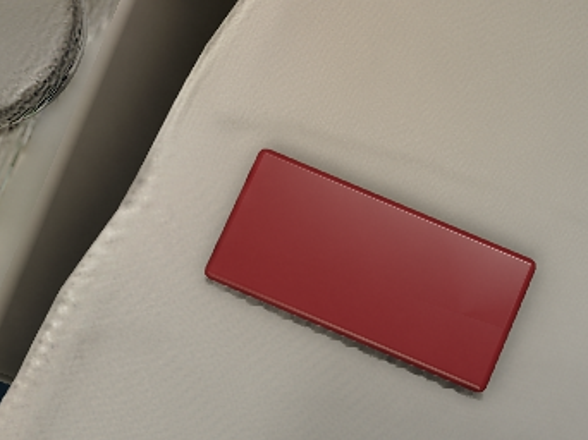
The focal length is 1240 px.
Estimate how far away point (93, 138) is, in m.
0.79
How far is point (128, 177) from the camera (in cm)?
88.7
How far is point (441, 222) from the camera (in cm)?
61.4
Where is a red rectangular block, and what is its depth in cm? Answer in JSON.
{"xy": [422, 305], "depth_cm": 60.6}
